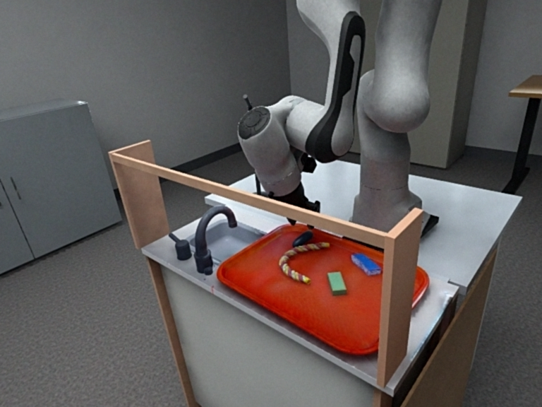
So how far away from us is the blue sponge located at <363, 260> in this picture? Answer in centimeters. 83.8 cm
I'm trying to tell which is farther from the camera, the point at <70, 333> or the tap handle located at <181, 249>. the point at <70, 333>
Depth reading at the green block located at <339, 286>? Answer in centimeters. 76.4 cm
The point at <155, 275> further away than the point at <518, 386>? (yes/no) no
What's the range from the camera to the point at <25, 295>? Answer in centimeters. 207.3 cm
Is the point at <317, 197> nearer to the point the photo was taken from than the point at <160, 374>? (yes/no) yes
